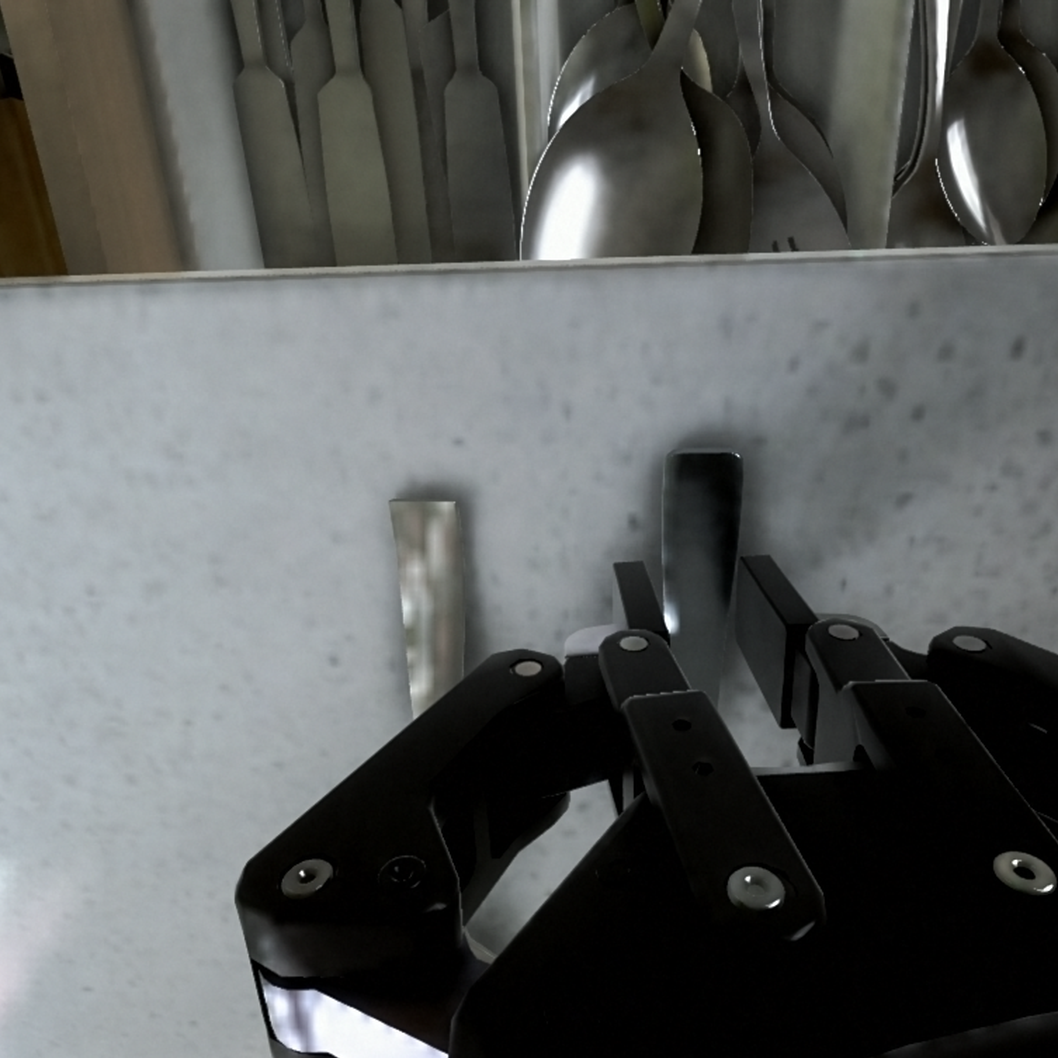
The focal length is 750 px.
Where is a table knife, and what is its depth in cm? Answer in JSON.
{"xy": [276, 210], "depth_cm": 29.4}
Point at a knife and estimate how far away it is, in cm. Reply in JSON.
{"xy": [444, 63], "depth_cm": 27.6}
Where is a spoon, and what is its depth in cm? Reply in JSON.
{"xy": [998, 181], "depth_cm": 27.6}
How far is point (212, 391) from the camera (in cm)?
16.7
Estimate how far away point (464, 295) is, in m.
0.16
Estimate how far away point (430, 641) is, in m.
0.18
